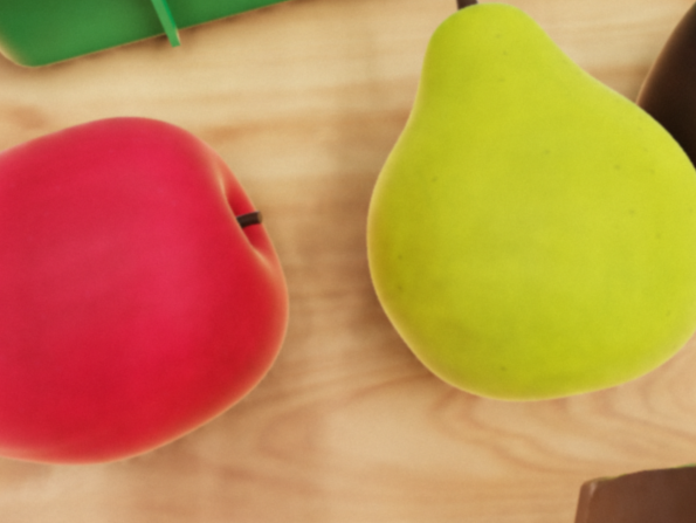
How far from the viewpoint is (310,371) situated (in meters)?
0.18

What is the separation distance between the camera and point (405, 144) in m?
0.14

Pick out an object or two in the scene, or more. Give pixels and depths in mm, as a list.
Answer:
- green pear (510, 174): 124 mm
- red fruit (68, 305): 123 mm

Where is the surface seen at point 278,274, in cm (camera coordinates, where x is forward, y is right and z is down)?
(15.6, -1.5, 0.3)

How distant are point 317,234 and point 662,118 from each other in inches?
3.48

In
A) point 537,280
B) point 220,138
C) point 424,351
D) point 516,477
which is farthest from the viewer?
point 220,138

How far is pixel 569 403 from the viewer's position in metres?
0.18

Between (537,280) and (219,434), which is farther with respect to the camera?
(219,434)

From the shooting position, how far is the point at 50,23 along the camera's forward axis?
0.19m

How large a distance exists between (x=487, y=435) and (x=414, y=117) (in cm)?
7.9

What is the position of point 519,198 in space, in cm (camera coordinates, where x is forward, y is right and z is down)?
(12.2, 2.9, -1.1)

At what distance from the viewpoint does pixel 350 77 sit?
0.21 meters

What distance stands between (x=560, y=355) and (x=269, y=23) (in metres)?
0.14

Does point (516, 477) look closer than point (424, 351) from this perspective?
No

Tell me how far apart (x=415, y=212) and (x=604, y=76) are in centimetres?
10.5

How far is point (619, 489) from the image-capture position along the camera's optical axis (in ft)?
0.24

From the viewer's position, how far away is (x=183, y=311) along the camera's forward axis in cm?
12.7

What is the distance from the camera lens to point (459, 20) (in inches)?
5.90
